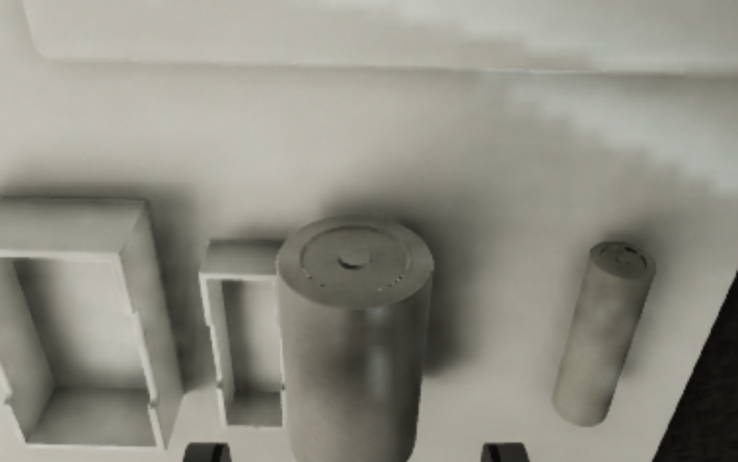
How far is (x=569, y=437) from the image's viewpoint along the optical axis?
0.20 metres

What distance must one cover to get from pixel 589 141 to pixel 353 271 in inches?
2.29

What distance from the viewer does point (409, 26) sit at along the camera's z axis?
0.379 feet

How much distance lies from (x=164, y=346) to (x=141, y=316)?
0.02 m

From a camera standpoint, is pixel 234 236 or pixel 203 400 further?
pixel 203 400

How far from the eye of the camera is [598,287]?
151mm

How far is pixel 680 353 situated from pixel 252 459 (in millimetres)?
130

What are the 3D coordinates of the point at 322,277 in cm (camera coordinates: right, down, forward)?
(-1.0, 1.0, 13.5)

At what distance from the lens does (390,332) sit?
0.13 meters

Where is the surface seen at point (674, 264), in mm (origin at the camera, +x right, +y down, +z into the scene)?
(75, 8, 162)

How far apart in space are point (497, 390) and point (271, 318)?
0.07 metres

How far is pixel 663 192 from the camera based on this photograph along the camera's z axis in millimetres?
150

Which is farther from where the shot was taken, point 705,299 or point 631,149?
point 705,299

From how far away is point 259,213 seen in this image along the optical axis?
0.505ft

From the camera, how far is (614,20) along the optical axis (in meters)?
0.12

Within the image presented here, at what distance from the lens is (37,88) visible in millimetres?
136

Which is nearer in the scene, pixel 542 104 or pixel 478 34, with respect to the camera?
pixel 478 34

